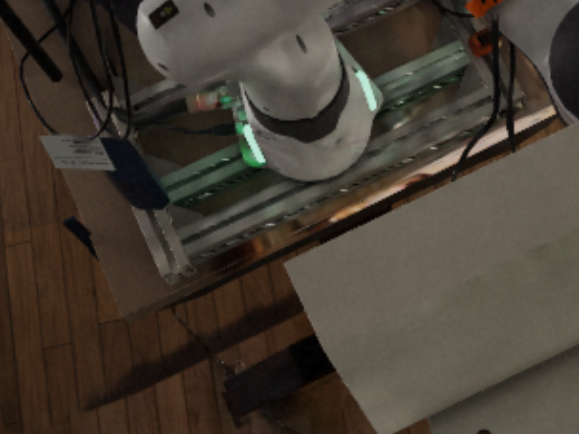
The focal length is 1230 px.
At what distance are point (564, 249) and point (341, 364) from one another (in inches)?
3.75

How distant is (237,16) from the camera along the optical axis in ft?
3.854

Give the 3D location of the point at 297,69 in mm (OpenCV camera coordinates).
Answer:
(8, -152, 1293)

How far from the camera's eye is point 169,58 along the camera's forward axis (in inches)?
46.67

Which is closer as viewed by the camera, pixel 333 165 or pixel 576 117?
pixel 576 117

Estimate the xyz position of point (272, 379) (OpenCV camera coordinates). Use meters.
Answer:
(-0.031, 0.289, 2.188)

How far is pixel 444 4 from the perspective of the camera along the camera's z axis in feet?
5.136

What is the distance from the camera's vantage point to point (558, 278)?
1.599 feet

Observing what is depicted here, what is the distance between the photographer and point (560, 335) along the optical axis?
0.569 m

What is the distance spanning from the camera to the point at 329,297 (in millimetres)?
452

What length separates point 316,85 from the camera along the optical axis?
133.2 centimetres

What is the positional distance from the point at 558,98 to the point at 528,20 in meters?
0.121

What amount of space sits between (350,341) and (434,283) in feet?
0.122

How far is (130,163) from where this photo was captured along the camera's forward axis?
4.776ft
